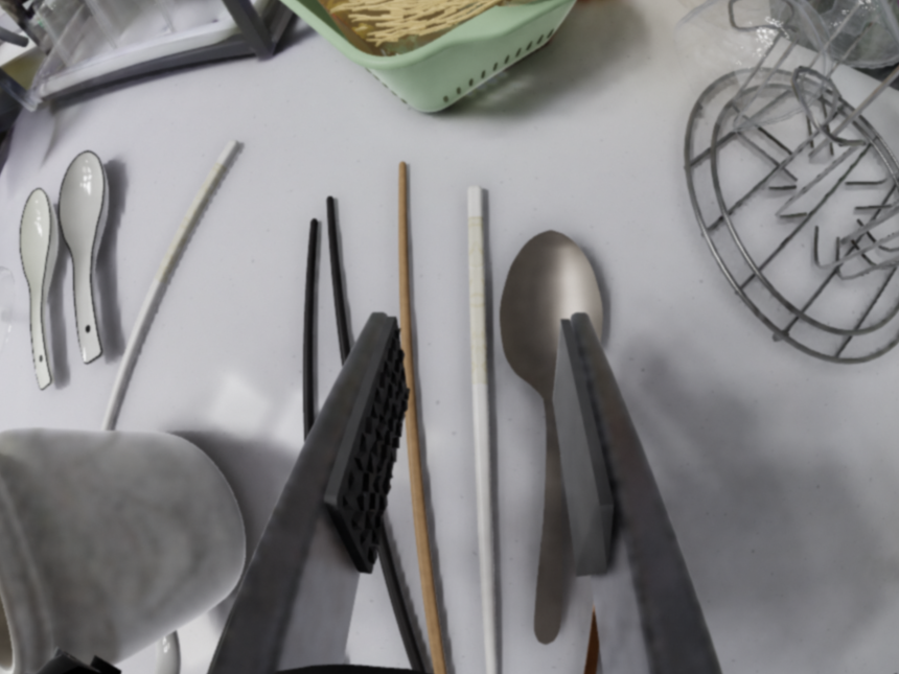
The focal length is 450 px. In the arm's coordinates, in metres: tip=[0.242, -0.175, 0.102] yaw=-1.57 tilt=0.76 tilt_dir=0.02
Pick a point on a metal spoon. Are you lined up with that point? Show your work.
Metal spoon: pixel (532, 298)
Spot straight below the gripper: (486, 375)
Error right in the image ≈ 0.016 m
Error up in the image ≈ 0.028 m
Image right, in the arm's axes = (cos(yaw), sin(yaw)) = (cos(-1.57), sin(-1.57)) = (0.001, -1.000)
Image up, in the arm's axes = (-sin(yaw), cos(yaw)) = (1.000, 0.001)
Move = error right × image right + error up × image up = 0.016 × (0.001, -1.000) + 0.028 × (1.000, 0.001) = (0.028, -0.016) m
Goal = tip + move = (0.242, -0.175) + (0.028, -0.016) = (0.270, -0.191) m
Distance to move = √(0.028² + (-0.016)²) = 0.032 m
Lined up (within 0.02 m)? 0.032 ≥ 0.02, so no
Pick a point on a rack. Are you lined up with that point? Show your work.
Rack: pixel (114, 69)
Spot straight below the gripper: (486, 375)
Error right in the image ≈ -0.251 m
Error up in the image ≈ 0.181 m
Image right, in the arm's axes = (cos(yaw), sin(yaw)) = (cos(-1.57), sin(-1.57)) = (0.001, -1.000)
Image up, in the arm's axes = (-sin(yaw), cos(yaw)) = (1.000, 0.001)
Move = error right × image right + error up × image up = -0.251 × (0.001, -1.000) + 0.181 × (1.000, 0.001) = (0.181, 0.251) m
Goal = tip + move = (0.242, -0.175) + (0.181, 0.251) = (0.423, 0.076) m
Distance to move = √(0.181² + 0.251²) = 0.309 m
Lined up (within 0.02 m)? 0.309 ≥ 0.02, so no
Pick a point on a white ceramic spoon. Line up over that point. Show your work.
White ceramic spoon: pixel (77, 198)
Spot straight below the gripper: (486, 375)
Error right in the image ≈ -0.247 m
Error up in the image ≈ 0.088 m
Image right, in the arm's axes = (cos(yaw), sin(yaw)) = (cos(-1.57), sin(-1.57)) = (0.001, -1.000)
Image up, in the arm's axes = (-sin(yaw), cos(yaw)) = (1.000, 0.001)
Move = error right × image right + error up × image up = -0.247 × (0.001, -1.000) + 0.088 × (1.000, 0.001) = (0.088, 0.247) m
Goal = tip + move = (0.242, -0.175) + (0.088, 0.247) = (0.330, 0.072) m
Distance to move = √(0.088² + 0.247²) = 0.262 m
Lined up before moving (within 0.02 m)? 0.262 ≥ 0.02, so no
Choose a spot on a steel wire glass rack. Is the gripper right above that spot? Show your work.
Steel wire glass rack: pixel (879, 219)
Spot straight below the gripper: (486, 375)
Error right in the image ≈ 0.166 m
Error up in the image ≈ 0.054 m
Image right, in the arm's axes = (cos(yaw), sin(yaw)) = (cos(-1.57), sin(-1.57)) = (0.001, -1.000)
Image up, in the arm's axes = (-sin(yaw), cos(yaw)) = (1.000, 0.001)
Move = error right × image right + error up × image up = 0.166 × (0.001, -1.000) + 0.054 × (1.000, 0.001) = (0.054, -0.166) m
Goal = tip + move = (0.242, -0.175) + (0.054, -0.166) = (0.296, -0.341) m
Distance to move = √(0.054² + (-0.166)²) = 0.175 m
Lined up (within 0.02 m)? 0.175 ≥ 0.02, so no
